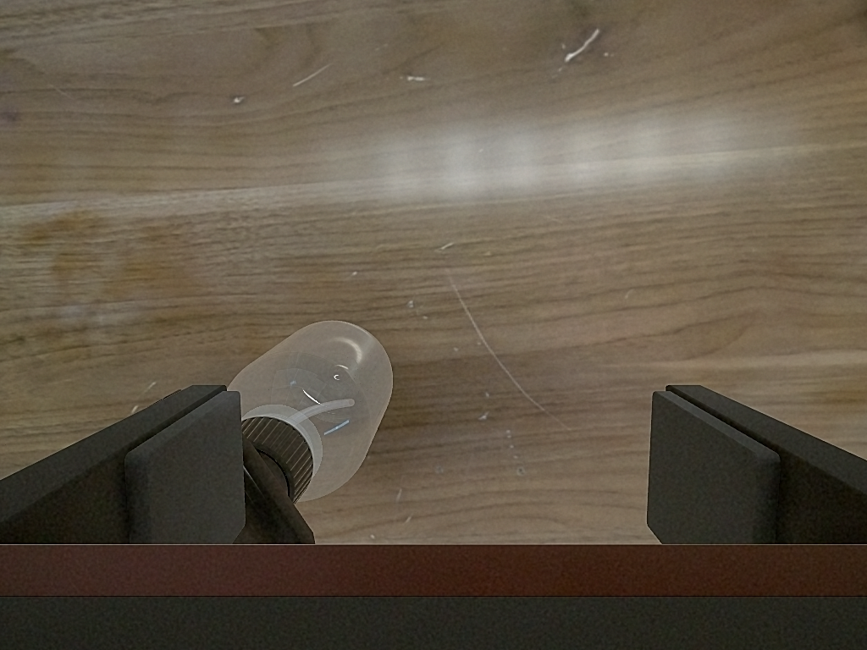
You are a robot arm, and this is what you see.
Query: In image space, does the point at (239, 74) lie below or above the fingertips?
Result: above
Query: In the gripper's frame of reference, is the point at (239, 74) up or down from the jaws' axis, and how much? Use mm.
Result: up: 130mm
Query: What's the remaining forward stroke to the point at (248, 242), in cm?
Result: about 20.5cm
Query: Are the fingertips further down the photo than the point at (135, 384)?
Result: yes
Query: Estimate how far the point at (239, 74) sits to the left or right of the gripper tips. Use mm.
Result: left: 101mm
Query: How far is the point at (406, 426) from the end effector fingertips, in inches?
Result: about 8.5in
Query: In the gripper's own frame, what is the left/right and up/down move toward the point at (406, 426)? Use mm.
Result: left: 17mm and down: 56mm
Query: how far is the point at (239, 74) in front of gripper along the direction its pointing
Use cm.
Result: about 20.2cm
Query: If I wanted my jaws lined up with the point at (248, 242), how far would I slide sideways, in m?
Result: left: 0.101m
